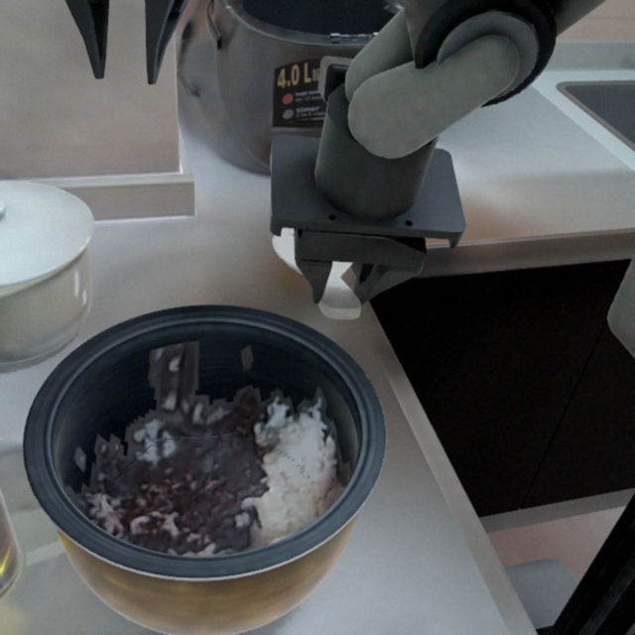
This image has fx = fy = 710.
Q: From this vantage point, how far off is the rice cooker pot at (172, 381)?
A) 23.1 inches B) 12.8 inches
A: A
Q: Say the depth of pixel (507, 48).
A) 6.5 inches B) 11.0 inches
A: B
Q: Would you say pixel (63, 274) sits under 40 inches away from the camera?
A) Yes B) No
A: A
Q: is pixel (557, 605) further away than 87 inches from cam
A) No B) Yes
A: A
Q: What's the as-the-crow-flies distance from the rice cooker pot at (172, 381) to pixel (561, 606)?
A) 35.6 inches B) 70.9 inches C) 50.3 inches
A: A
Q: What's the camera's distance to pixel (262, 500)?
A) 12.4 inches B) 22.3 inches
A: B
